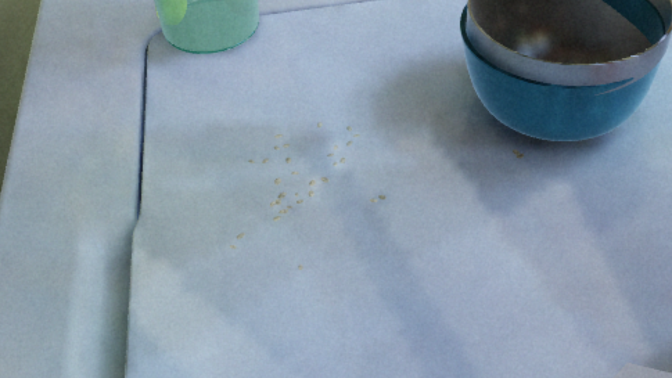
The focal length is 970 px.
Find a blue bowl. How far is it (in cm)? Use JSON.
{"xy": [545, 100], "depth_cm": 52.0}
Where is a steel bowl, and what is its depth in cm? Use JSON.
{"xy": [577, 40], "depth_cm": 61.1}
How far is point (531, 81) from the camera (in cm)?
51.6
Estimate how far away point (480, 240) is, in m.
0.499
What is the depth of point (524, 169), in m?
0.540
